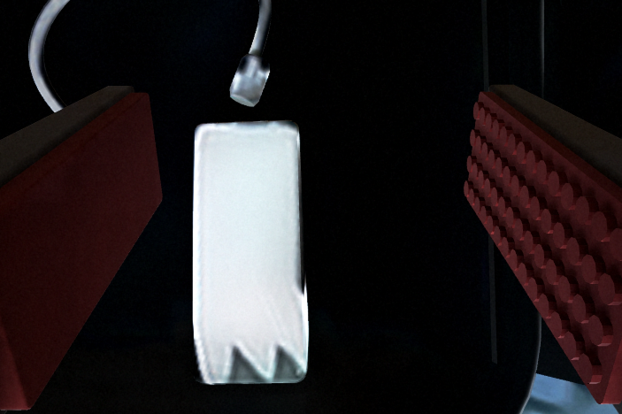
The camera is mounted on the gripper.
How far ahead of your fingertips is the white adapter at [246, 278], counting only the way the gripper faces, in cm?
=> around 2.8cm
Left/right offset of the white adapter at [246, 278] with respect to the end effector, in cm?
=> 1.9cm left
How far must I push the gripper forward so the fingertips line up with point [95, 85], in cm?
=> around 8.0cm
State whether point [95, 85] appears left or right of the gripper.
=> left
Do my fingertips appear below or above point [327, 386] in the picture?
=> above
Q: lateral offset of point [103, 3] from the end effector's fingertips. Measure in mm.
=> 70mm left
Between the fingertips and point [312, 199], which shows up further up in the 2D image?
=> the fingertips
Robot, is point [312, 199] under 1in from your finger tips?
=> no
